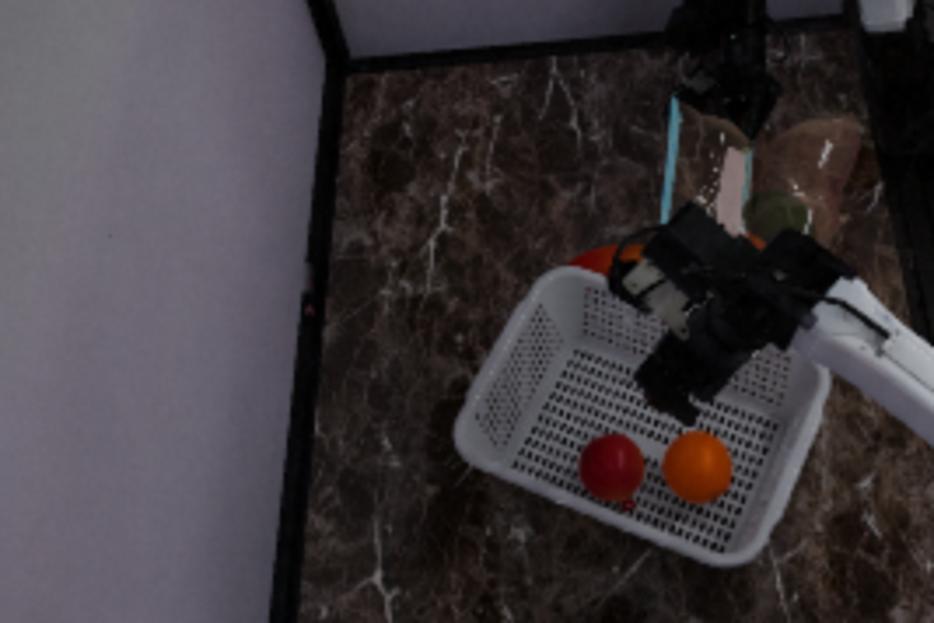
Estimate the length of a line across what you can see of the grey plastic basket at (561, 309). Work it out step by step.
Real size ≈ 35.6 cm
Edges: (490, 351), (796, 476)
Size in the image = sqrt((796 - 490)^2 + (476 - 351)^2) = 331 px
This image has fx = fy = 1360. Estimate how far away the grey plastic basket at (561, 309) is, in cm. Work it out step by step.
Distance = focal length * real size / size in the image = 1360 * 35.6 / 331 = 146.3 cm
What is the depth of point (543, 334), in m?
1.57
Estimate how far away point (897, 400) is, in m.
1.02
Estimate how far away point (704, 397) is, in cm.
118.9
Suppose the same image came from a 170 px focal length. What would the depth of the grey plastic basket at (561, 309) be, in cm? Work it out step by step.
Distance = focal length * real size / size in the image = 170 * 35.6 / 331 = 18.3 cm
